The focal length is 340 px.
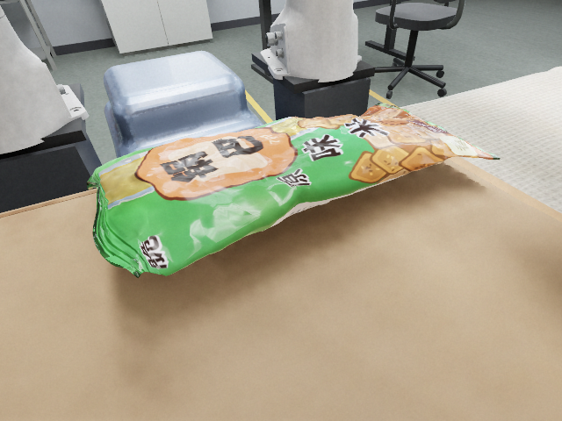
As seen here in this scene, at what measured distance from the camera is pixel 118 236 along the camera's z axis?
0.411ft

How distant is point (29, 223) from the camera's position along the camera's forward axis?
181 millimetres

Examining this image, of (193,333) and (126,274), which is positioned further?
(126,274)

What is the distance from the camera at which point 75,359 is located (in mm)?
122

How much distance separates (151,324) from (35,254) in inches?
2.97

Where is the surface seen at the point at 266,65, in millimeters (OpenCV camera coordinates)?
(-27, -284, 662)

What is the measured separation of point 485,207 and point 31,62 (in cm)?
54.7

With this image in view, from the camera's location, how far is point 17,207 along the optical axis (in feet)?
1.645

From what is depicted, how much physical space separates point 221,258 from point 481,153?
14.3cm

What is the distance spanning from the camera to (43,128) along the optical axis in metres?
0.472

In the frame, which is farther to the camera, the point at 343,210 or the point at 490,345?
the point at 343,210

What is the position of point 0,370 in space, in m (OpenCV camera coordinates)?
(-0.096, 0.055, 0.120)

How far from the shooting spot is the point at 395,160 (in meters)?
0.156

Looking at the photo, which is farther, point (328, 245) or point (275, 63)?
point (275, 63)

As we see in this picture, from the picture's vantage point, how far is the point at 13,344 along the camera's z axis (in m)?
0.128

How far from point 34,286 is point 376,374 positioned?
5.61 inches

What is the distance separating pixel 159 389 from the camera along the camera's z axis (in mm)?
112

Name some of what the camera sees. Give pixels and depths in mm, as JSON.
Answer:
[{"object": "green snack bag", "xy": [144, 212], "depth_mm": 131}]
